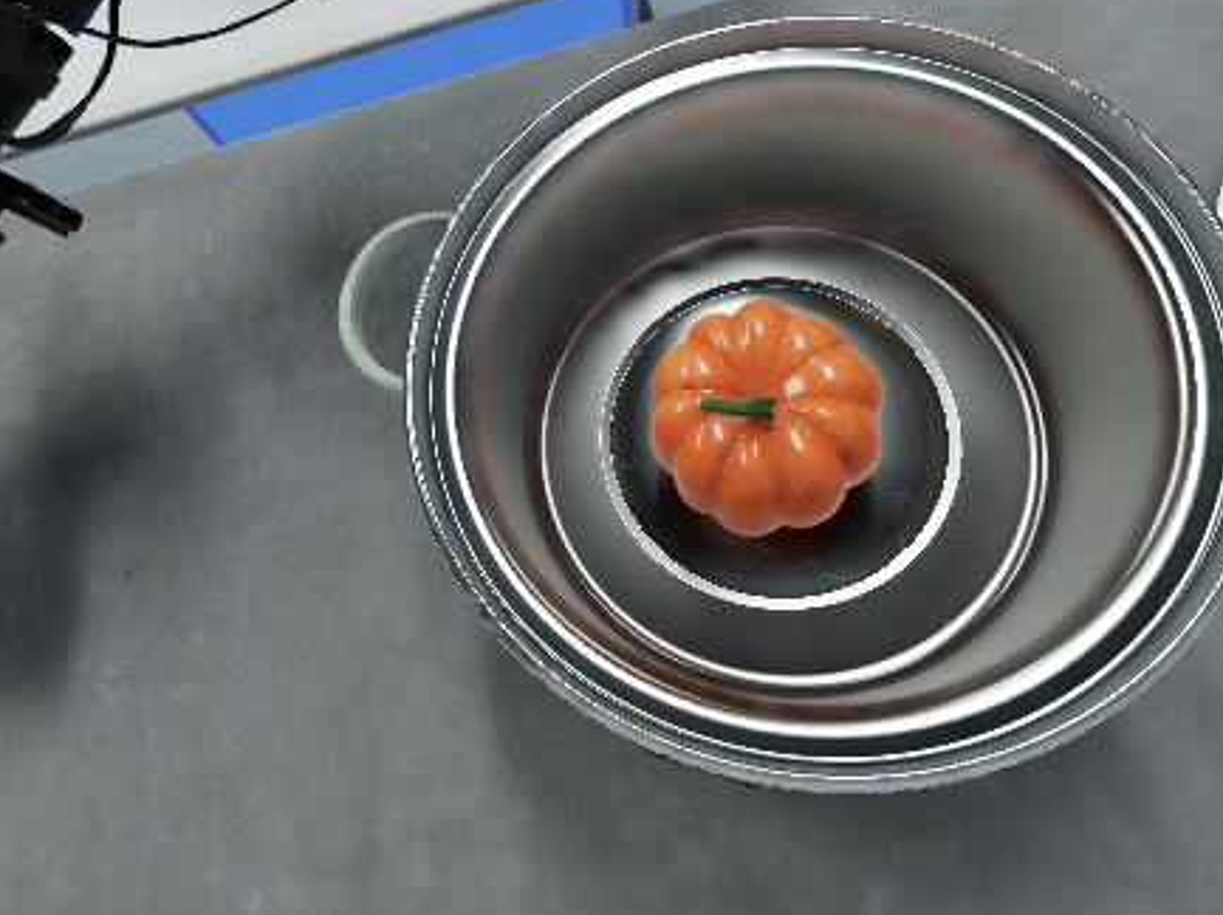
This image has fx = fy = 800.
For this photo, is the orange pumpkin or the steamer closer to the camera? the orange pumpkin
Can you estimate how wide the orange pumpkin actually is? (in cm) 7.6 cm
